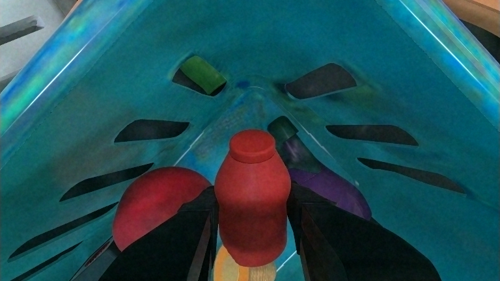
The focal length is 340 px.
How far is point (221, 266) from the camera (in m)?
0.21
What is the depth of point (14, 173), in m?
0.09
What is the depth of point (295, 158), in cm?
18.8
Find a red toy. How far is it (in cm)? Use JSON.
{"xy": [262, 204], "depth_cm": 12.5}
